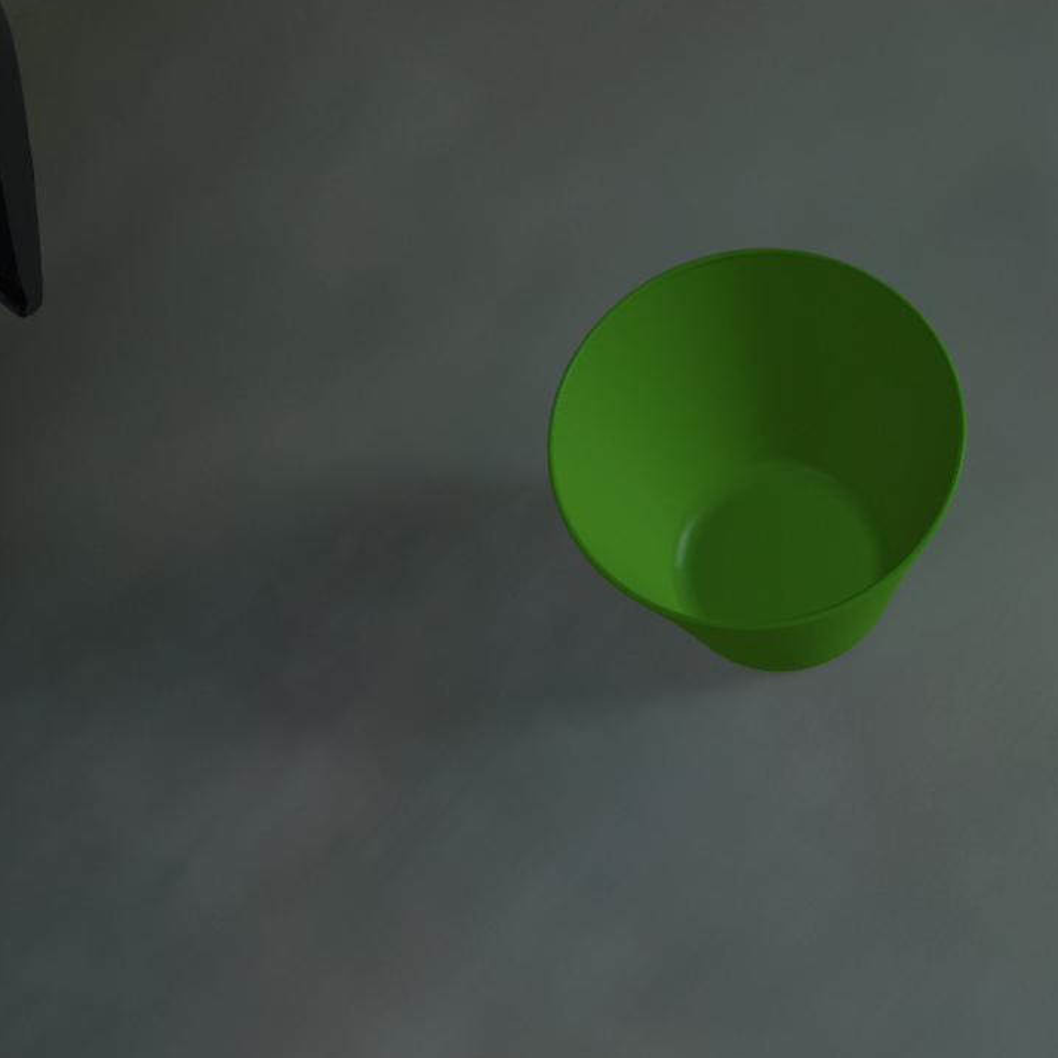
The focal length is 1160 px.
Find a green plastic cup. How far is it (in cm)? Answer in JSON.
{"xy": [754, 454], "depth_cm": 30.0}
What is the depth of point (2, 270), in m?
0.178
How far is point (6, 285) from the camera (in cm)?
17.9
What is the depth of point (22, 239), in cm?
18.3
